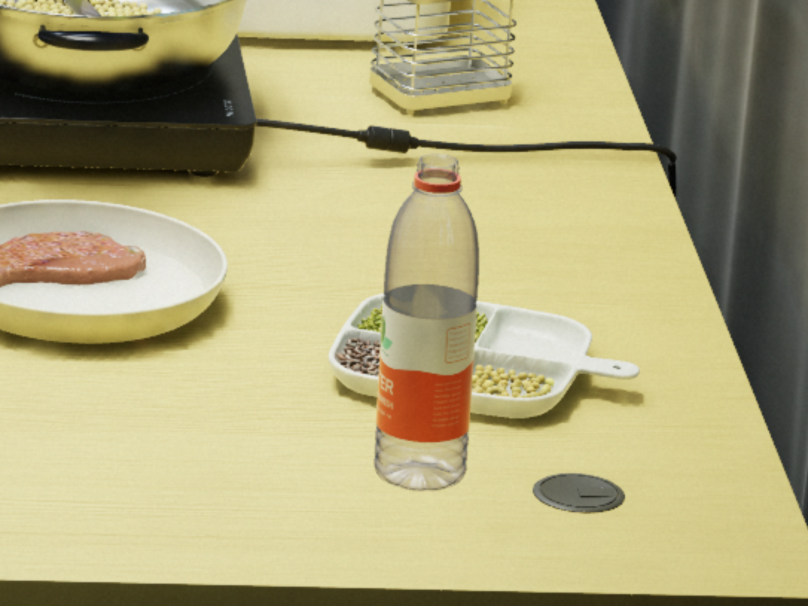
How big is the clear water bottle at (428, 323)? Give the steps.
Actual span ≈ 22.5 cm
Opposite edges: (419, 491), (438, 153)
Span in the image = √((438 − 419)² + (491 − 153)²) = 339 px
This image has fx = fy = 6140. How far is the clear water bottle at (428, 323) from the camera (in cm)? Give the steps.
Depth = focal length × actual span ÷ span in the image = 6140 × 22.5 ÷ 339 = 407.5 cm
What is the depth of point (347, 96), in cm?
473.4
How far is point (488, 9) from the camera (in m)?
4.937
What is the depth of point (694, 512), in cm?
403.2
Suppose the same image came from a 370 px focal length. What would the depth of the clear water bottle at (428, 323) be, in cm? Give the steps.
Depth = focal length × actual span ÷ span in the image = 370 × 22.5 ÷ 339 = 24.6 cm
